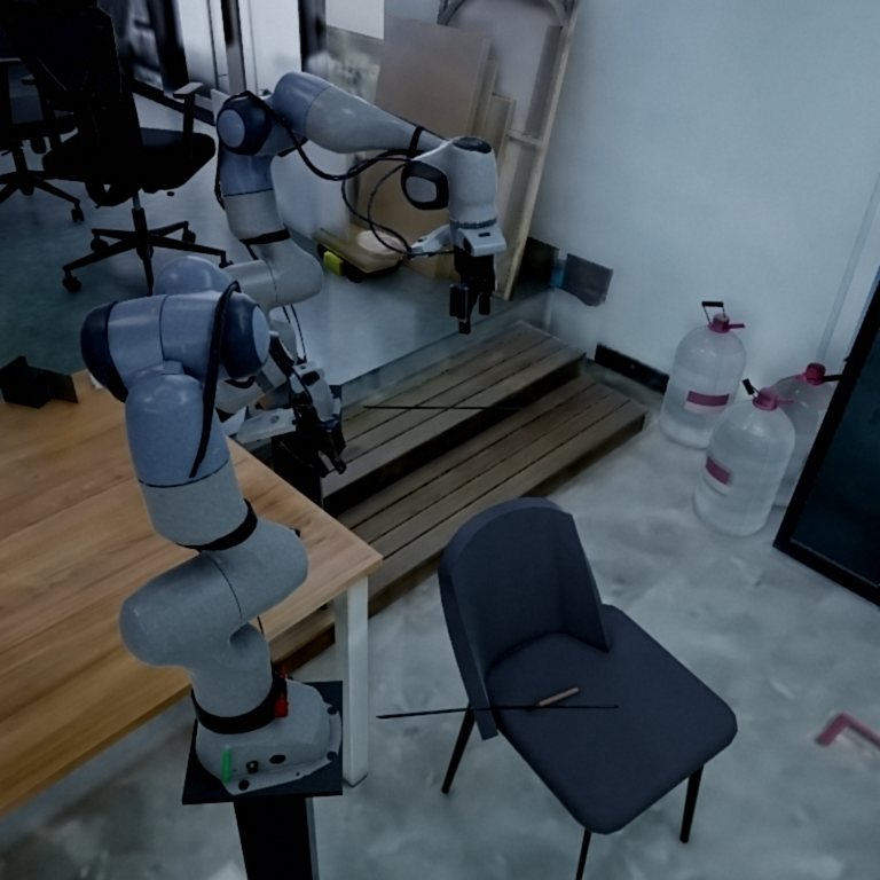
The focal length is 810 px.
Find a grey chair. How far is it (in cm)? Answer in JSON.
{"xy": [539, 633], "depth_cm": 180.6}
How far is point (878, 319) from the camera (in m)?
2.219
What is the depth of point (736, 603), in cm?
256.6
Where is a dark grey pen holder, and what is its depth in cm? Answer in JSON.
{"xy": [30, 384], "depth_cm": 189.1}
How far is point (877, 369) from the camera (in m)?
2.279
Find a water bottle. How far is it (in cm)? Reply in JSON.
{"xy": [741, 452], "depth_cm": 260.6}
